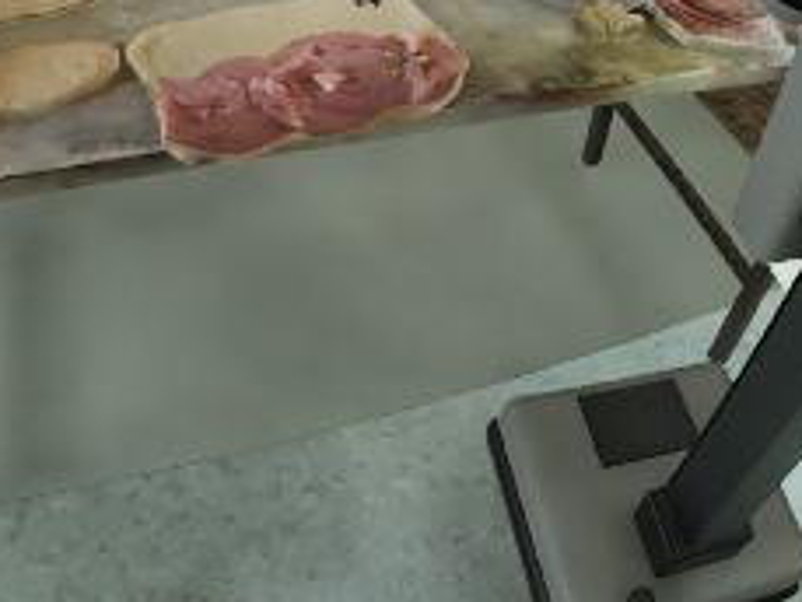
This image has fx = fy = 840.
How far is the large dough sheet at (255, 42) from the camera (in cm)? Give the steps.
Real span ≈ 32.5 cm
Opposite edges: (129, 65), (419, 14)
Span in the image = √((419 - 129)² + (65 - 14)²) = 294 px
Depth = focal length × real span / span in the image = 840 × 32.5 / 294 = 92.9 cm
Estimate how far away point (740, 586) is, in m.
1.144
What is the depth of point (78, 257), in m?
1.940
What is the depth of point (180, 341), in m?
1.763
